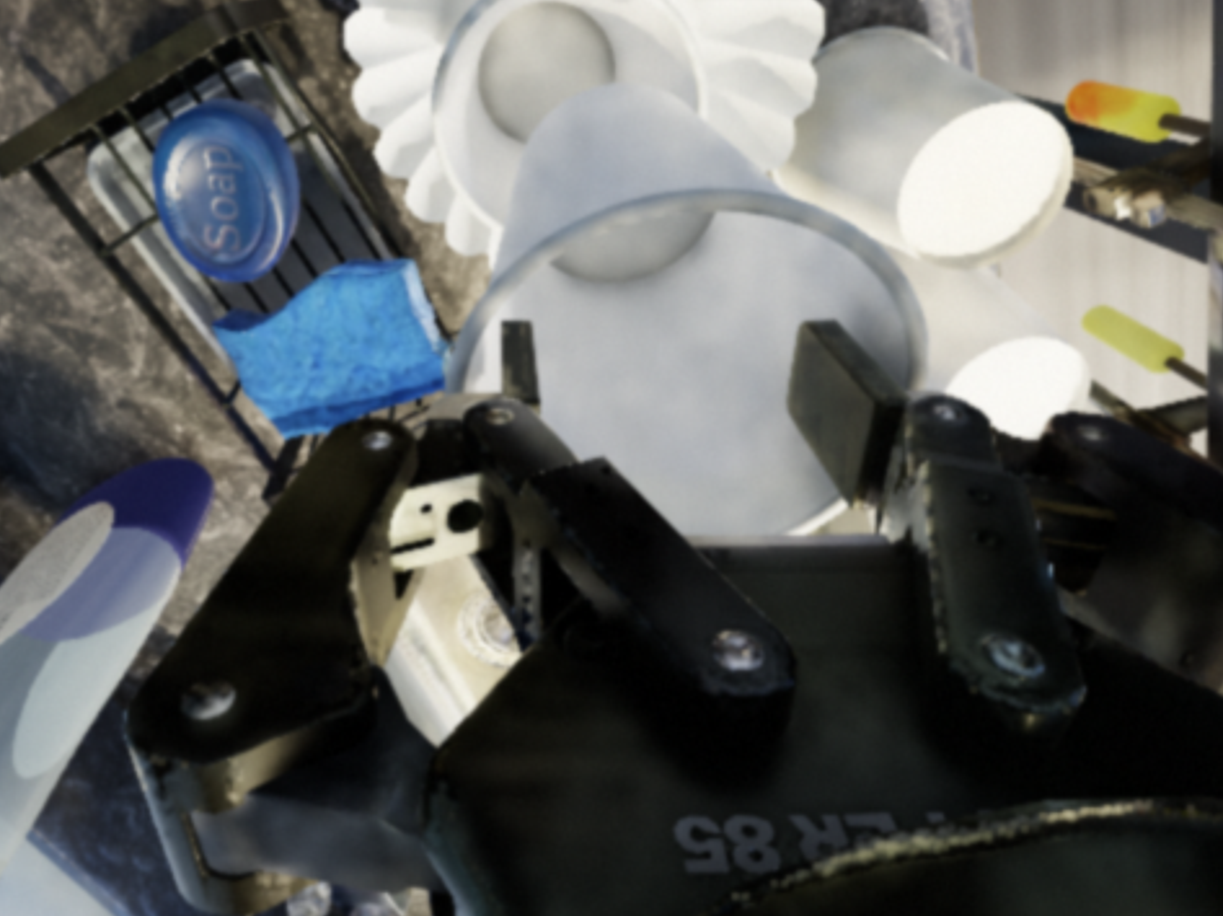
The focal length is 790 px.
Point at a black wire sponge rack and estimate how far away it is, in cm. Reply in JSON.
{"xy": [210, 29], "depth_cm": 26.9}
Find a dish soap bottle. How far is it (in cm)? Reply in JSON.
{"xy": [76, 578], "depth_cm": 36.6}
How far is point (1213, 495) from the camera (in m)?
0.102
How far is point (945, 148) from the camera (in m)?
0.279
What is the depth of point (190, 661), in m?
0.080
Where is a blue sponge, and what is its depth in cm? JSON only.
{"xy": [358, 350], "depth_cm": 35.2}
